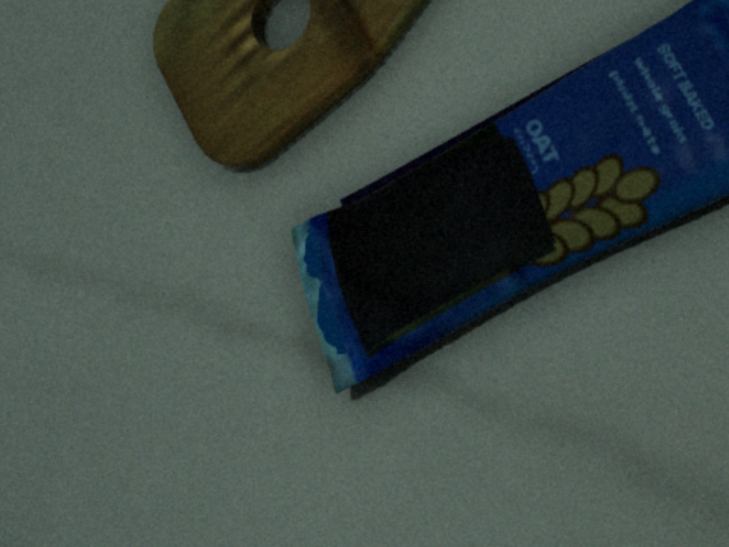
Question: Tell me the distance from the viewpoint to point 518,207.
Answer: 31.1 centimetres, roughly.

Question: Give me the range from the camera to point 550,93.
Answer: Looks like 31.3 centimetres.

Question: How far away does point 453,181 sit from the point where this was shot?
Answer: Close to 32.0 centimetres.

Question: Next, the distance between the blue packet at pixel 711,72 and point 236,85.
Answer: Roughly 13.5 centimetres in a straight line.

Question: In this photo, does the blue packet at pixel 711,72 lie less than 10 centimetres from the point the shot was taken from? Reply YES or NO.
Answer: NO

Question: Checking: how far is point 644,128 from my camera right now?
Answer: Looks like 29.8 centimetres.

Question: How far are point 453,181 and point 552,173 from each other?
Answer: 2.6 centimetres

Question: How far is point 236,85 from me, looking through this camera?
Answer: Somewhere near 36.3 centimetres.

